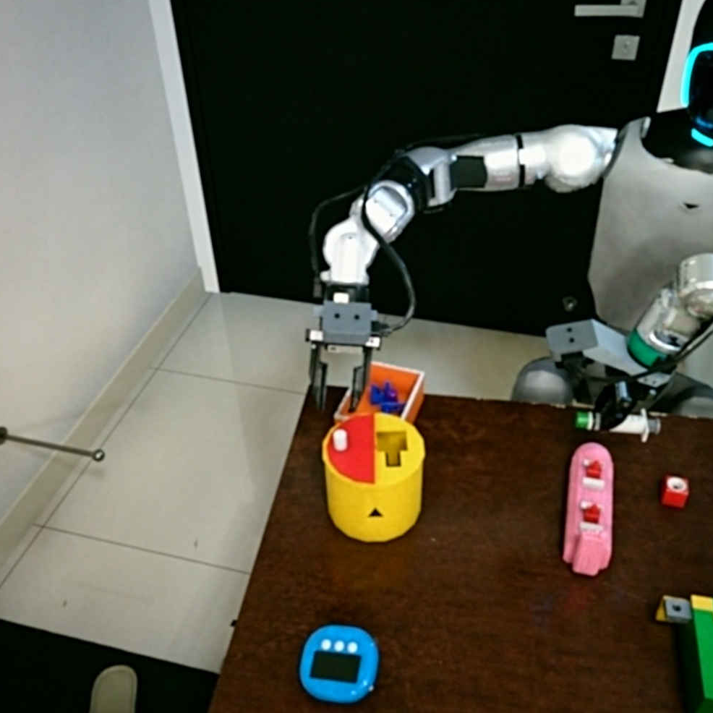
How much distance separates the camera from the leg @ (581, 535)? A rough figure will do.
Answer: 83 centimeters
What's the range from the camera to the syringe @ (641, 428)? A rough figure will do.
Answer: 91 centimeters
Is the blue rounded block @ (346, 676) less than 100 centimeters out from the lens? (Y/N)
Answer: Y
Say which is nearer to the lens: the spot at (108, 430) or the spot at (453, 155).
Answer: the spot at (453, 155)
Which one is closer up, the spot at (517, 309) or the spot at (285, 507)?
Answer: the spot at (285, 507)
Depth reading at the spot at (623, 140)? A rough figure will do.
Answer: 95 centimeters
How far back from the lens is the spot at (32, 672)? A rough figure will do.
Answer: 157 centimeters
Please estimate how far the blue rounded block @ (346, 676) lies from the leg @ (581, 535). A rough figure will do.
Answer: 29 centimeters
